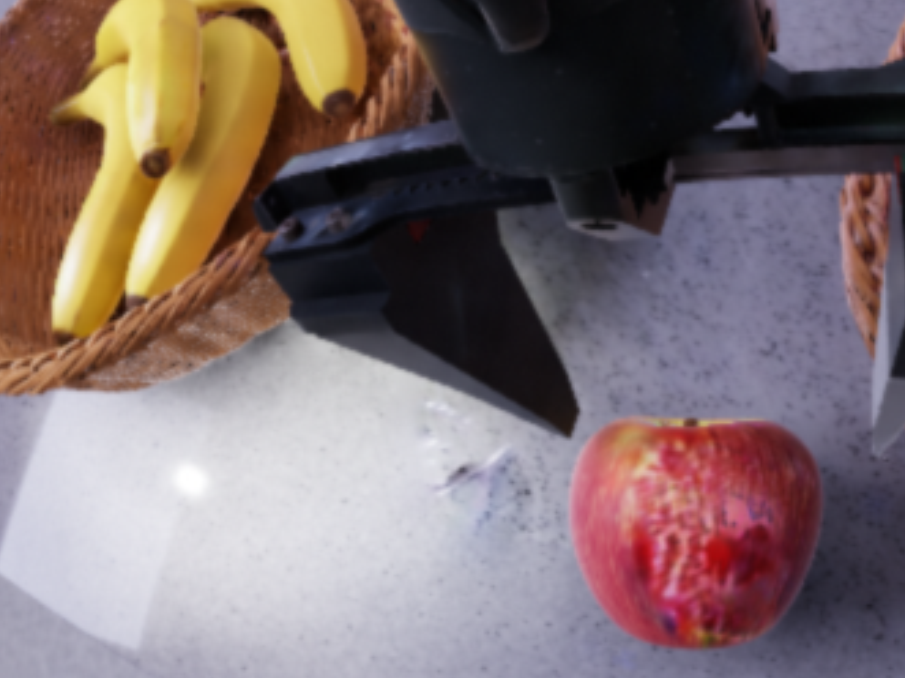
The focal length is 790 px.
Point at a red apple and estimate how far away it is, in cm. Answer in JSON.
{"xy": [720, 507], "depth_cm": 19.5}
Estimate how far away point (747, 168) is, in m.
0.133
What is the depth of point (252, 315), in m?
0.290
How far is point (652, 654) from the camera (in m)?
0.258
